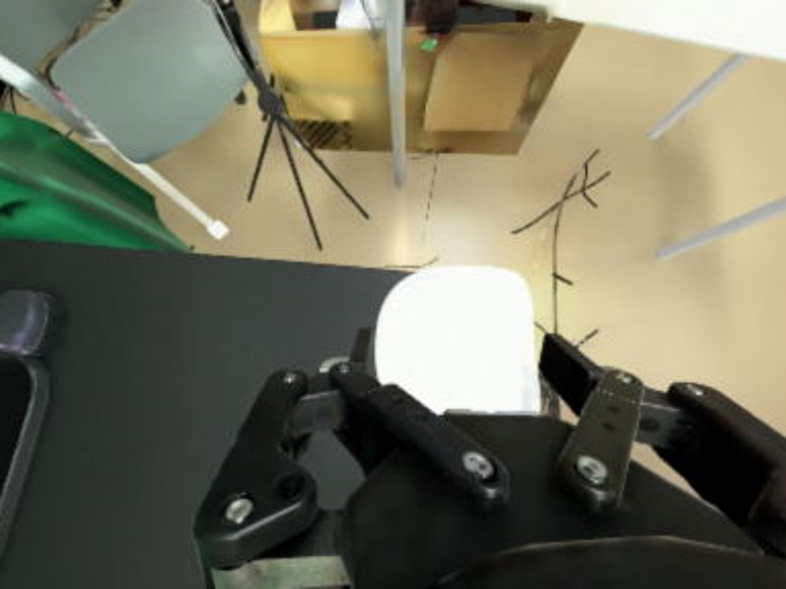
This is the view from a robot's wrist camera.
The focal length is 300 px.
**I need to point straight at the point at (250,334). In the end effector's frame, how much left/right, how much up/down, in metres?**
0.205 to the left, then 0.084 down

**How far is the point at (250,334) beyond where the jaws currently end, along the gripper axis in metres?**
0.174

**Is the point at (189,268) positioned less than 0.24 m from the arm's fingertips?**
no

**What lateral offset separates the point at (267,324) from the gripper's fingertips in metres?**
0.186 to the left

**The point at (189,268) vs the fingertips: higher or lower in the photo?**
higher

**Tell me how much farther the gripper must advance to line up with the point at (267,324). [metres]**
0.181

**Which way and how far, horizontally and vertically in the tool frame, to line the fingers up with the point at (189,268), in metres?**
0.295 to the left, then 0.013 down

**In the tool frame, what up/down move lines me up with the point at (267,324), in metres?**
0.073 down

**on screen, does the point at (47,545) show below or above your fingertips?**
below

